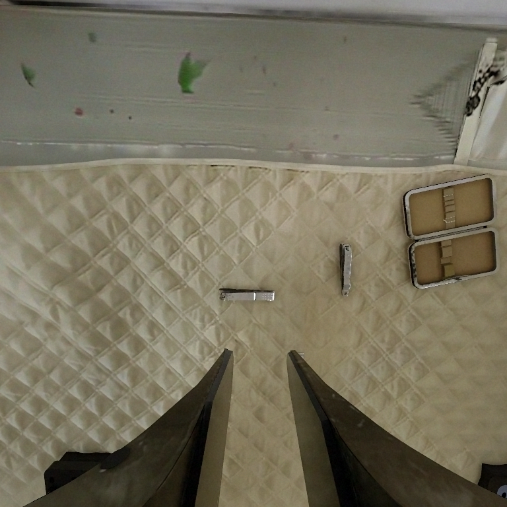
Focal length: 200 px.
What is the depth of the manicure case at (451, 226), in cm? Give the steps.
Real span ≈ 12.3 cm
Endpoints: (447, 182), (458, 282)
Span in the image = sqrt((458 - 447)^2 + (282 - 182)^2) = 101 px
Distance from the camera = focal length * real span / span in the image = 200 * 12.3 / 101 = 24.4 cm
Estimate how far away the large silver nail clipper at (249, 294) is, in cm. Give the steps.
Real span ≈ 7.2 cm
Endpoints: (218, 294), (274, 294)
Span in the image = 274 - 218 = 56 px
Distance from the camera = focal length * real span / span in the image = 200 * 7.2 / 56 = 25.7 cm
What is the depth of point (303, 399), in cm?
7.8
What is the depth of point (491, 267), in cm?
25.1
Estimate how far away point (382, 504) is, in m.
0.034
